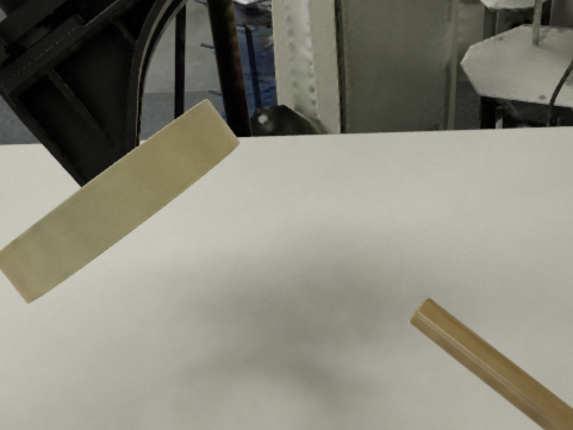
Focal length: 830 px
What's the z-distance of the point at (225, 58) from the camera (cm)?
~90.7 cm
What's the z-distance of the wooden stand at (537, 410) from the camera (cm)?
~21.1 cm
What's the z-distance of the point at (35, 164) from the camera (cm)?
~61.6 cm
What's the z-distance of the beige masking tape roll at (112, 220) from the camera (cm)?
~30.7 cm
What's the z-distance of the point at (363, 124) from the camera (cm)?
~130.0 cm
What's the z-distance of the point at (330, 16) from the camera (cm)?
~117.0 cm
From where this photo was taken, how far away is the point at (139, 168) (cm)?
~30.9 cm
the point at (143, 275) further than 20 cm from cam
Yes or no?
yes
